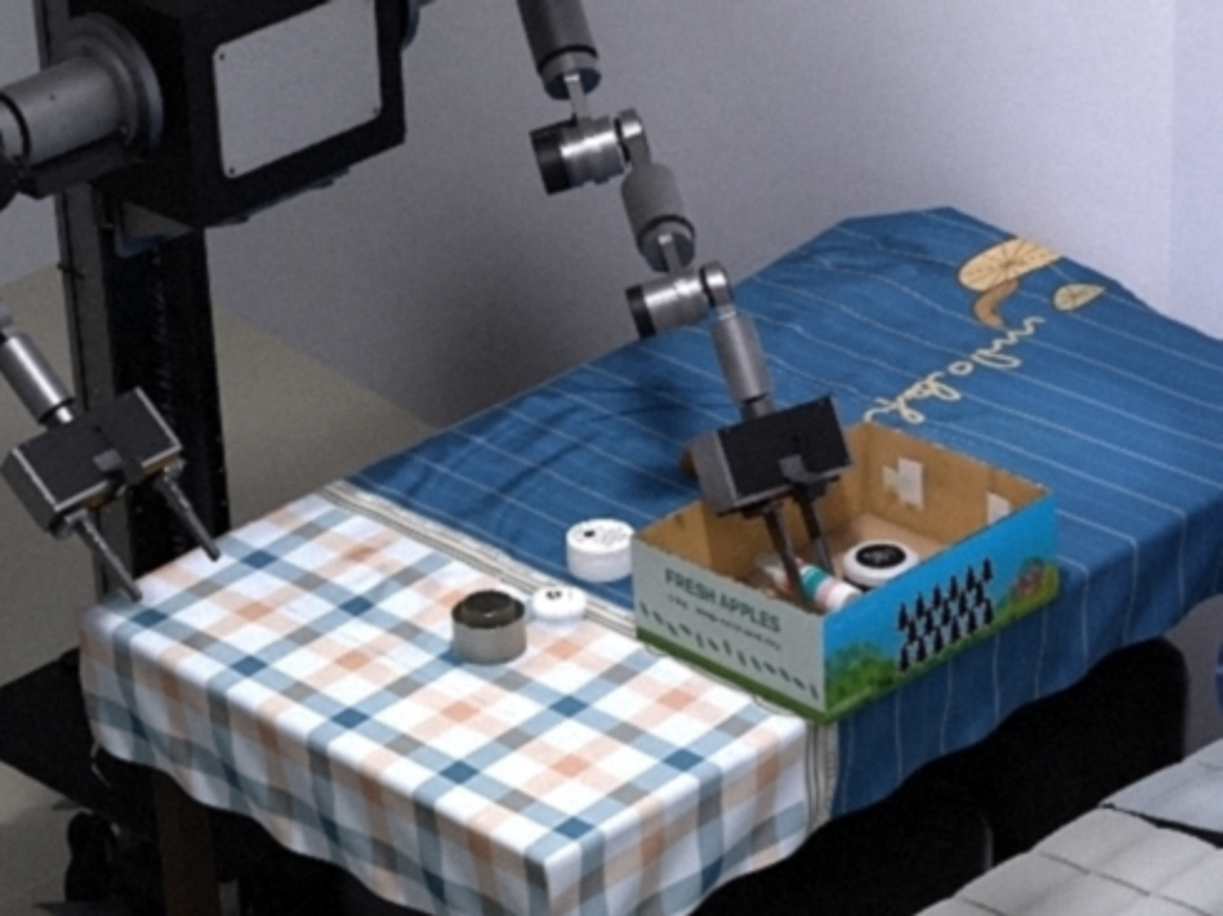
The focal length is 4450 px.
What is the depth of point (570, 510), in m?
4.609
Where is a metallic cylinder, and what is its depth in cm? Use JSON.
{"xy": [482, 647], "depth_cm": 432.8}
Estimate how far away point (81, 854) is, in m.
5.066
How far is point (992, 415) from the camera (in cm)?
473.8
